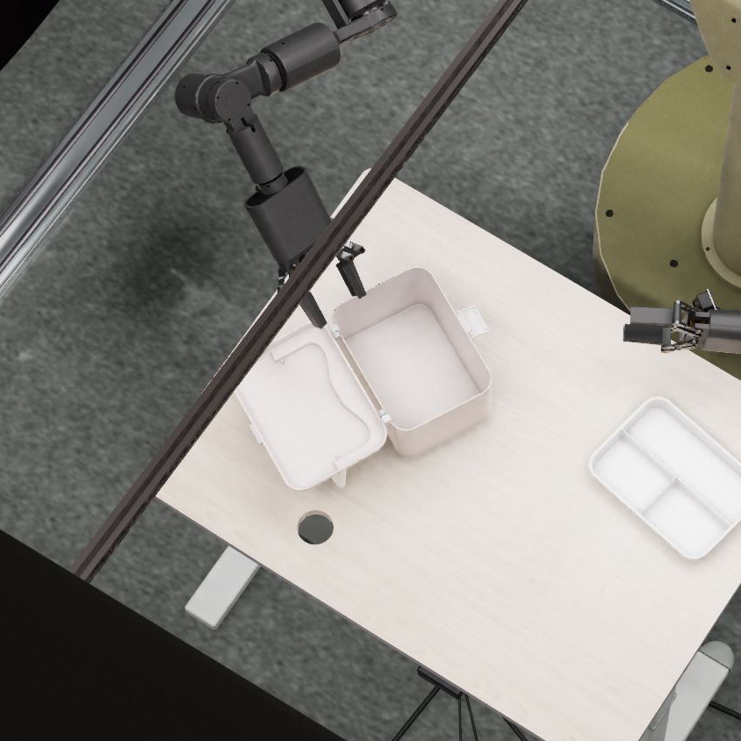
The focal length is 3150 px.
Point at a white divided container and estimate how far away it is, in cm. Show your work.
Location: (700, 514)
Edges: (619, 427), (733, 528)
Apparent span = sqrt((733 - 619)^2 + (528 - 427)^2) = 152 px
Actual span ≈ 21.8 cm
Distance = focal length * actual span / apparent span = 3150 * 21.8 / 152 = 451.8 cm
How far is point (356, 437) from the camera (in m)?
4.379
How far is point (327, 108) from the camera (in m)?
5.360
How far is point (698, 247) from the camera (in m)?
4.875
